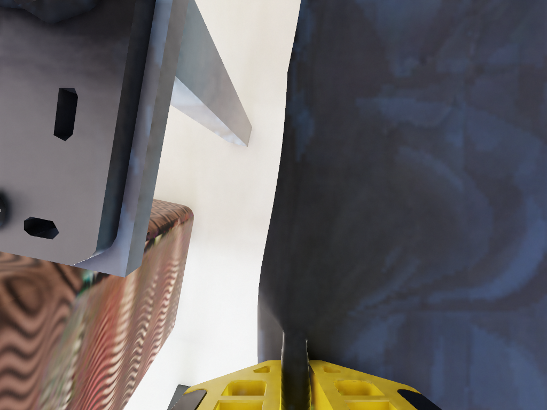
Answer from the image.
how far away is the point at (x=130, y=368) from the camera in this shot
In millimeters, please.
377
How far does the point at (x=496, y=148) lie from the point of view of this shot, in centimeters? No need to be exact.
10
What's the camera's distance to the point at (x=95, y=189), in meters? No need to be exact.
0.08
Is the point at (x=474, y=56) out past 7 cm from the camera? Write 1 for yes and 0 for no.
1
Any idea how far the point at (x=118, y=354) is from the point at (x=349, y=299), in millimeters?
344
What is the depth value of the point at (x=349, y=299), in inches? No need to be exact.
4
